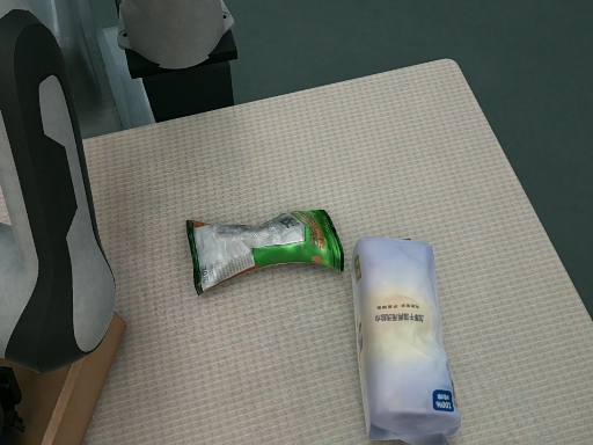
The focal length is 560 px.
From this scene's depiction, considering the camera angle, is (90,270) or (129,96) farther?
(129,96)

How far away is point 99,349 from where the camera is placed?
633 millimetres

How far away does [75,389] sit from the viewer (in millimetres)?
587

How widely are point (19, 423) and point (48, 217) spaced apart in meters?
0.366

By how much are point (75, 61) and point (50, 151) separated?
63.9 centimetres

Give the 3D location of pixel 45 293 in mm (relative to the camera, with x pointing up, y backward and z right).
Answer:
(-47, -376, -167)

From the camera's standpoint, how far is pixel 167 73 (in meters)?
0.893

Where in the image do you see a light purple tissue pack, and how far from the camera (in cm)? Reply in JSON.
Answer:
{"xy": [405, 338], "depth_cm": 61.5}

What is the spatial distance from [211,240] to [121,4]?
1.246ft

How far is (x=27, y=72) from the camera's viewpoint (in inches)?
12.49

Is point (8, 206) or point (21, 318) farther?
point (21, 318)

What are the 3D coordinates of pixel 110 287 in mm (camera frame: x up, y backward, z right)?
(-50, -431, -142)

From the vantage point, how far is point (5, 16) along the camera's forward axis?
12.26 inches

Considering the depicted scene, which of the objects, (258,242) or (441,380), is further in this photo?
(258,242)

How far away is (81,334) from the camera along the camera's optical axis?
0.401 m

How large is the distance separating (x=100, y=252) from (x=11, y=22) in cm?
17.2

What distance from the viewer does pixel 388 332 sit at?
0.621 metres

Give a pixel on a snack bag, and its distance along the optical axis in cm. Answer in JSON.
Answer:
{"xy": [218, 252], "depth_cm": 72.8}

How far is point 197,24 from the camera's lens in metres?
0.835
